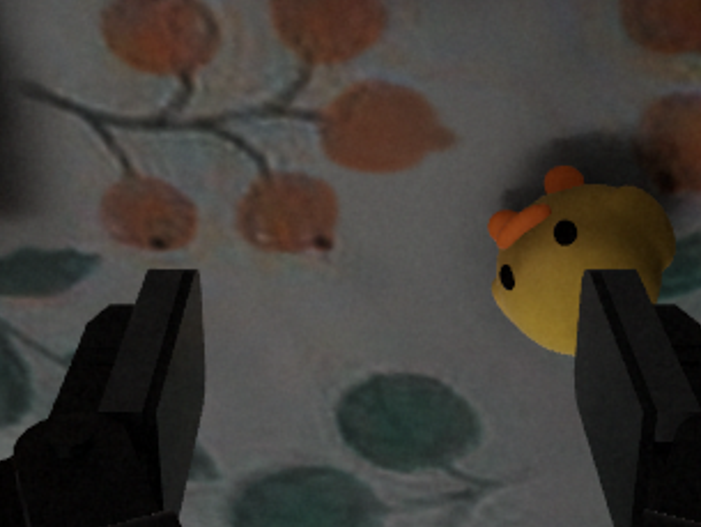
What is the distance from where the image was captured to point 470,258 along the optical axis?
255 mm

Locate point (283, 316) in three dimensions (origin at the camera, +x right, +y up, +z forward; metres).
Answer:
(-0.014, -0.011, 0.267)

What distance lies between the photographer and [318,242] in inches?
10.04

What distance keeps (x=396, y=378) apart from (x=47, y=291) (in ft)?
0.254

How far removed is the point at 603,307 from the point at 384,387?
119mm

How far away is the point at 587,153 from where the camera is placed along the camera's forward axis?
23.8 centimetres

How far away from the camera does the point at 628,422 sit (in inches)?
5.86

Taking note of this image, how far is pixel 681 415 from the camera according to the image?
0.465 feet

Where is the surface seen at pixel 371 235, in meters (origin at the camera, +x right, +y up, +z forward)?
(0.004, 0.006, 0.254)

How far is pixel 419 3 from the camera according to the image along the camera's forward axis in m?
0.222

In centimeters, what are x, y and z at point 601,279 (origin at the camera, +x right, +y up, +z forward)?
(3.4, -0.2, 16.9)

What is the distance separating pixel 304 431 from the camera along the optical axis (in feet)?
0.938

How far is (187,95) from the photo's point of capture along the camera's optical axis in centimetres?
23.8

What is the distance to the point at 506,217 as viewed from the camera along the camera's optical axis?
0.240 m

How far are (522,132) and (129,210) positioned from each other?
0.081 metres
